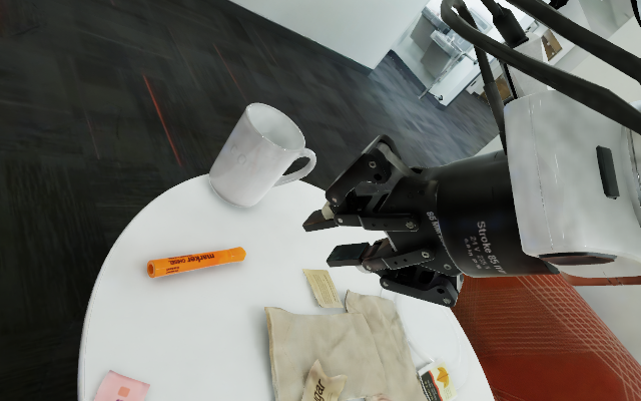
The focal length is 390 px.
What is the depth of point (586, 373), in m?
1.013
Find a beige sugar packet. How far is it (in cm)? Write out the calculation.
Location: (321, 279)
Edges: (314, 269), (332, 307)
Size in pixels = sqrt((332 - 314)^2 + (307 - 269)^2) = 42 px
Physical size: about 6.1 cm
Depth = focal length * physical size / size in pixels = 390 * 6.1 / 42 = 56.6 cm
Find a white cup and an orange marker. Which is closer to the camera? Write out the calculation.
White cup: at (248, 179), depth: about 51.2 cm
Orange marker: at (215, 258), depth: about 44.9 cm
Comparison: 44.9 < 51.2
Closer: orange marker
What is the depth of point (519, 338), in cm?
110.9
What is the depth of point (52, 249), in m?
1.119
